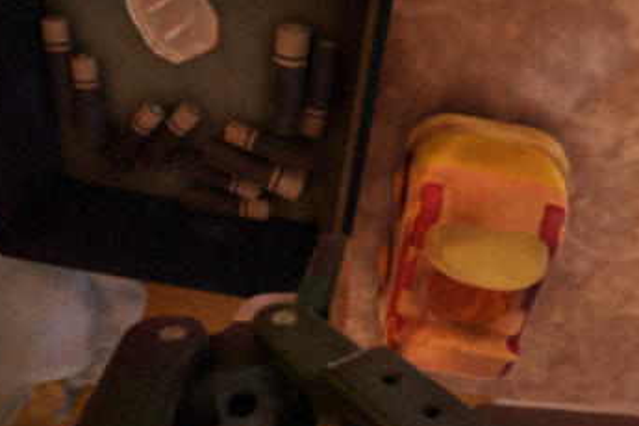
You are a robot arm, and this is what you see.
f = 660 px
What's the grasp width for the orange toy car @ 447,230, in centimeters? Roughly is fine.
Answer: 8 centimeters.
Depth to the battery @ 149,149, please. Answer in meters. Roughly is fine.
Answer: 0.32 meters.
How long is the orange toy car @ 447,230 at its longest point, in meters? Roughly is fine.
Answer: 0.12 meters.
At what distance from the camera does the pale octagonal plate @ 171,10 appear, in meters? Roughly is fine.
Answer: 0.29 meters.
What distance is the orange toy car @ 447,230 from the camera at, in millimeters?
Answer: 286 millimeters.
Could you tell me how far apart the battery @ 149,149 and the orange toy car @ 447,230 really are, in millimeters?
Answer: 152 millimeters.
